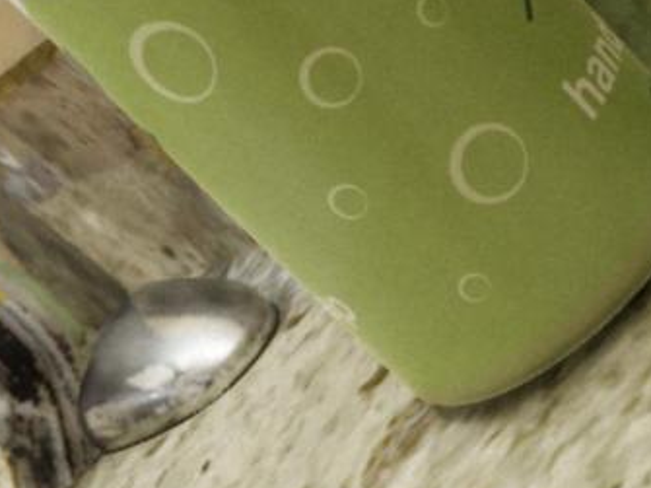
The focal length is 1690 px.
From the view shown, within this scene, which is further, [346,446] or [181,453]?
[181,453]

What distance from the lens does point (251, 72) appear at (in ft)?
0.81

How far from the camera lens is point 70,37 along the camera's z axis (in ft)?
0.85

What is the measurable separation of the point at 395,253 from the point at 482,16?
38 millimetres

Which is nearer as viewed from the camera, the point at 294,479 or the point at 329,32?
the point at 329,32

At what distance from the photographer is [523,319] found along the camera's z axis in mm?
262

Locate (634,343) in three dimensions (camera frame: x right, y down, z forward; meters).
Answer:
(0.046, 0.015, 0.256)

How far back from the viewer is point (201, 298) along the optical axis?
40.9cm

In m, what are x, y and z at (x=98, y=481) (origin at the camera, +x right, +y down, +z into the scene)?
(-0.056, 0.059, 0.415)

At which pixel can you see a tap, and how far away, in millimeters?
(10, 292), 421 millimeters

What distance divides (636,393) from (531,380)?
0.03 m

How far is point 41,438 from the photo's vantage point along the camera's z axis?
429mm

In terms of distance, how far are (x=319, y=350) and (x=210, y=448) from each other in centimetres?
3.3

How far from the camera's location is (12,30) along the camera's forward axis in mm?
439

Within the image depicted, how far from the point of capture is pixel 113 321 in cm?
43.0

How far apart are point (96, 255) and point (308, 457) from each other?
22.2 cm

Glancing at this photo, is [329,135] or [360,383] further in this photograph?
[360,383]

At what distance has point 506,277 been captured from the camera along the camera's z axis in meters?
0.26
